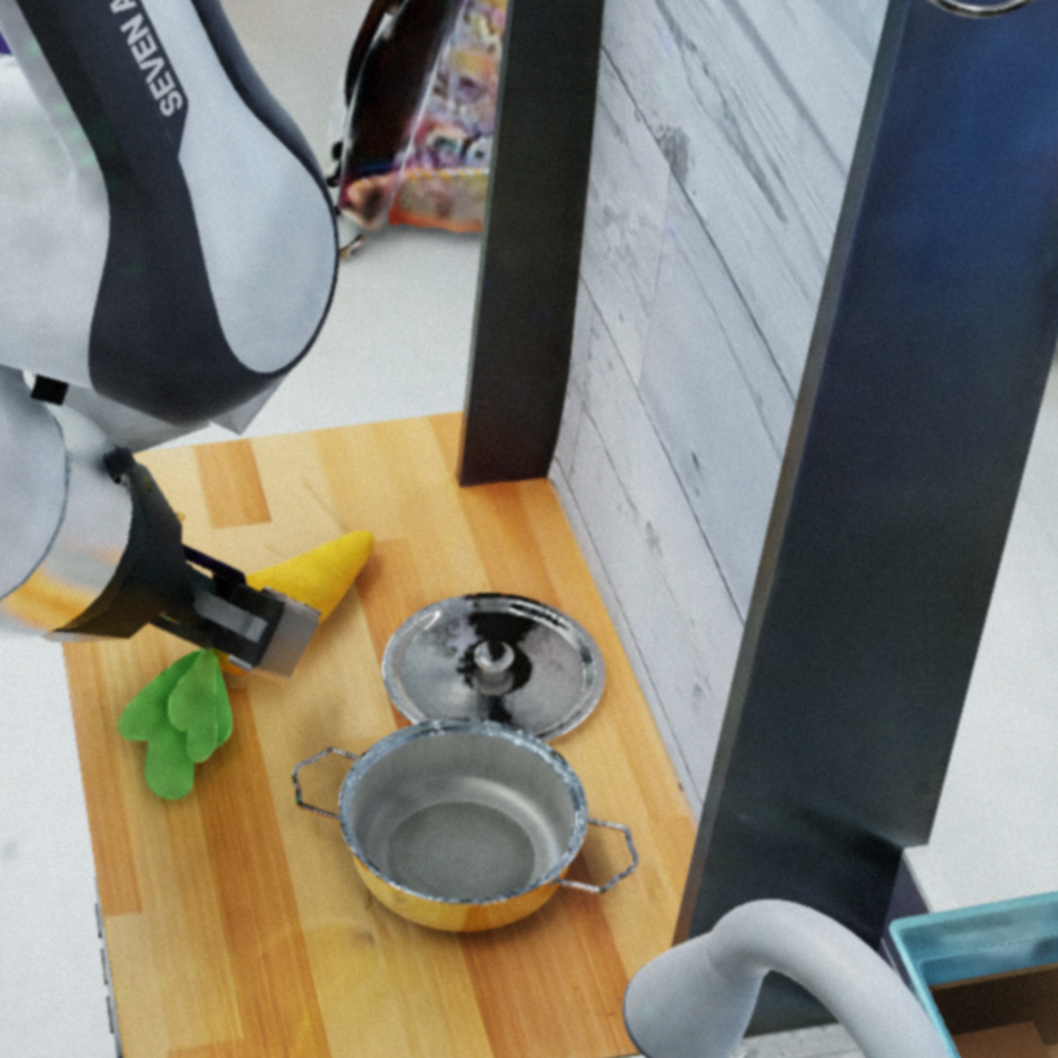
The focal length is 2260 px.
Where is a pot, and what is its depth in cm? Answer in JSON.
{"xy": [484, 830], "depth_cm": 92.8}
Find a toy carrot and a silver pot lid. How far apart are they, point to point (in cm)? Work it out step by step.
Toy carrot: pixel (193, 703), depth ≈ 96.0 cm
Silver pot lid: pixel (456, 672), depth ≈ 99.2 cm
Gap across the image ≈ 11.4 cm
Depth gap = 99.2 − 96.0 = 3.2 cm
Total distance = √(gap across the image² + depth gap²) = √(11.4² + 3.2²) = 11.8 cm
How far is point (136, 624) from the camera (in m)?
0.847
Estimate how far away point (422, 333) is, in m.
2.157
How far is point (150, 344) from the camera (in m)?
0.656
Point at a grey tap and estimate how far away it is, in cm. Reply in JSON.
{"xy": [695, 981], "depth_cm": 66.6}
